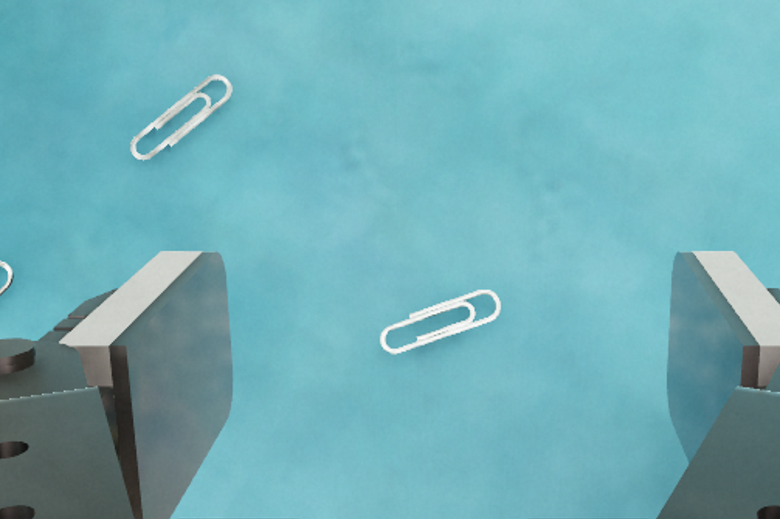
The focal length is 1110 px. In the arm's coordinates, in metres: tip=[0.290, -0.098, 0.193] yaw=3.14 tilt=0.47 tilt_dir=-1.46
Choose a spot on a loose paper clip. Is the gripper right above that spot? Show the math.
Loose paper clip: at (174, 138)
Spot straight below the gripper: (494, 394)
Gap right in the picture ~ -0.074 m
Gap up in the picture ~ 0.060 m
Picture right, in the arm's axes = (cos(yaw), sin(yaw)) = (cos(3.14), sin(3.14)) = (-1.000, 0.002)
Picture up, in the arm's axes = (-sin(yaw), cos(yaw)) = (-0.002, -1.000)
Move = gap right * picture right + gap up * picture up = -0.074 * (-1.000, 0.002) + 0.060 * (-0.002, -1.000) = (0.074, -0.060) m
Target = tip + move = (0.290, -0.098) + (0.074, -0.060) = (0.364, -0.158) m
Length of the move = sqrt(0.074**2 + (-0.060)**2) = 0.095 m
Lined up (within 0.02 m)? 0.095 >= 0.02, so no
